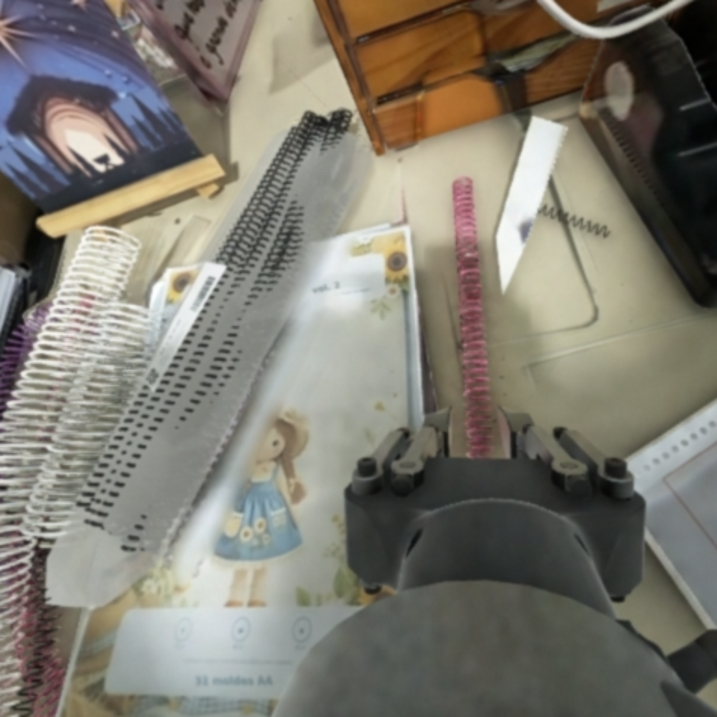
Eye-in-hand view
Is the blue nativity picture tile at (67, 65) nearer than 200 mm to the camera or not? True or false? False.
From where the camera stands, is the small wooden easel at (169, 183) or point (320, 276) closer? Point (320, 276).
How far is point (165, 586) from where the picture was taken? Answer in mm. 264 mm.
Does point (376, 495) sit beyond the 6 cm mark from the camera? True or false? True.
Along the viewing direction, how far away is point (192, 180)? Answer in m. 0.366 m.
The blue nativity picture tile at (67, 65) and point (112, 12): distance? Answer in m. 0.052 m.
